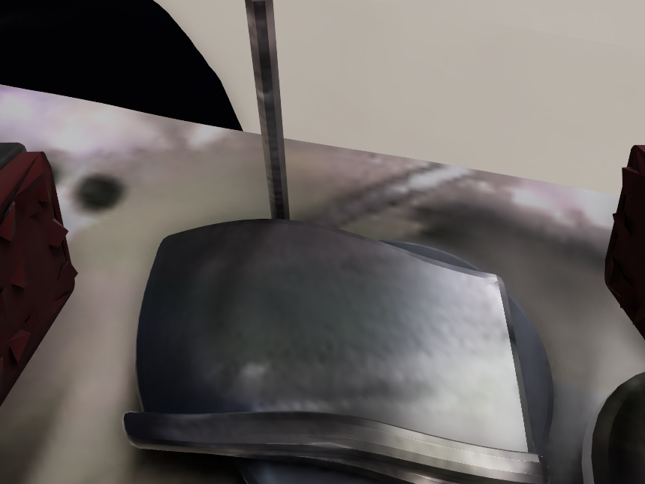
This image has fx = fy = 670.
Which of the spot at x=76, y=452 or the spot at x=8, y=173 is the shorter distance from the camera? Answer: The spot at x=8, y=173.
Which of the spot at x=76, y=116 or the spot at x=19, y=287 is the shorter distance from the camera? Answer: The spot at x=19, y=287.
Which of the spot at x=526, y=58 or the spot at x=621, y=433 is the shorter distance from the camera? Answer: The spot at x=621, y=433.
What's the range from the camera to the spot at x=438, y=382? Don't use digits. Answer: Eight centimetres.
